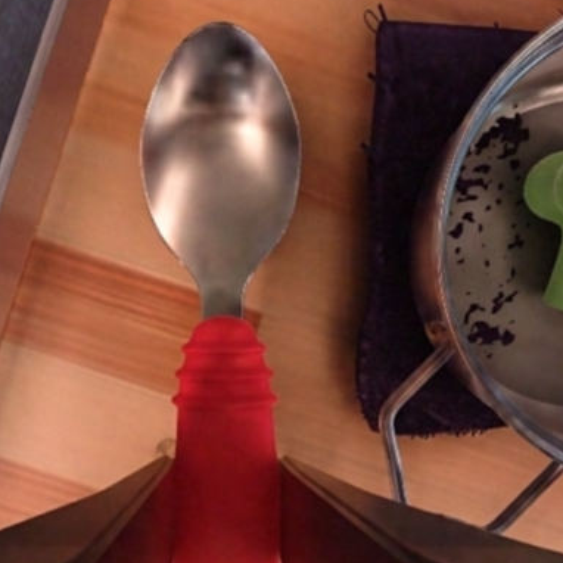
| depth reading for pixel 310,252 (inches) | 6 |
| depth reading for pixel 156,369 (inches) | 5 |
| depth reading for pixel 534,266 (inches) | 5 |
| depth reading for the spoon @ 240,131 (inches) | 4 |
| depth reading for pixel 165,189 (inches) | 4 |
